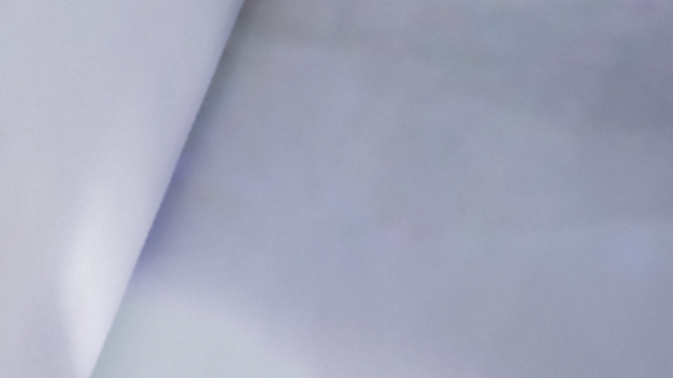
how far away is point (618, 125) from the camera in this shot ~0.419 m
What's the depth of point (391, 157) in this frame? ~0.420 m
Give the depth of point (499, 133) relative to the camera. ~0.420 m
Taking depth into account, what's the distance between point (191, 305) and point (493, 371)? ~0.038 m
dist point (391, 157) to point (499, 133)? ~0.014 m
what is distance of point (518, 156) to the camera ~0.418 m
